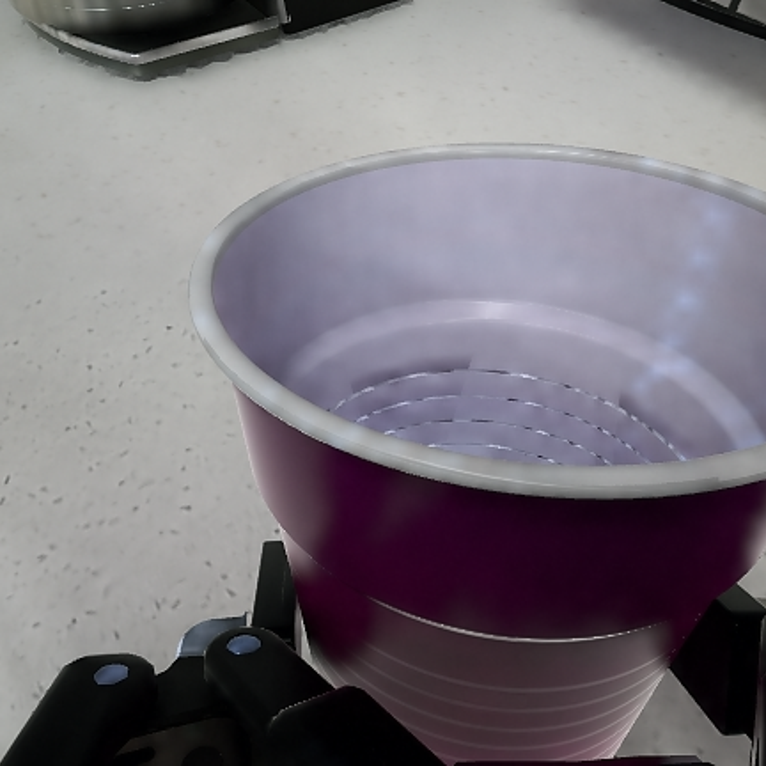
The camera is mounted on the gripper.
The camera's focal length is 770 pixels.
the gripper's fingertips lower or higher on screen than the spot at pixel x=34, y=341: lower
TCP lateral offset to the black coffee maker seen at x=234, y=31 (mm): left by 73
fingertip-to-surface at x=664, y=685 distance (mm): 84
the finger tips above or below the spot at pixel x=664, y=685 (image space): above
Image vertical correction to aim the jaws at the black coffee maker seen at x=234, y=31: up
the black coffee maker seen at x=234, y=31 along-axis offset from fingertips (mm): 298
